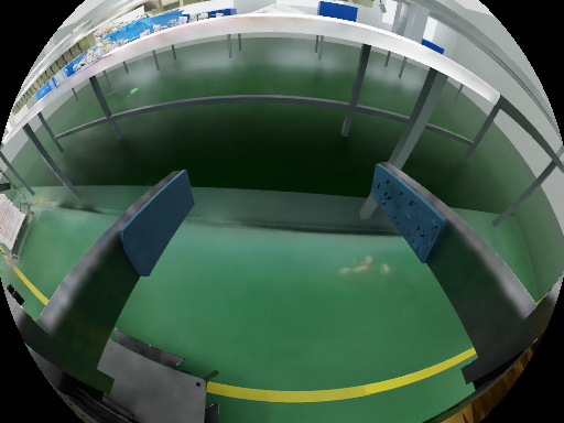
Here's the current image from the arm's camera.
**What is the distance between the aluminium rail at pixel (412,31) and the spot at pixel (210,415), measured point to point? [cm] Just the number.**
109.5

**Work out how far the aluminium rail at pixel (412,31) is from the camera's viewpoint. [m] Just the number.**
0.216

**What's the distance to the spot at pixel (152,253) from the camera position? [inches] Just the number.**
2.4

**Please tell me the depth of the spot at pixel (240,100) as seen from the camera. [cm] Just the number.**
109.2

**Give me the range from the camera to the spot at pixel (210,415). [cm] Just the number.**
34.6

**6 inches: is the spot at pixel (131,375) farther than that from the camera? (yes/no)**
yes

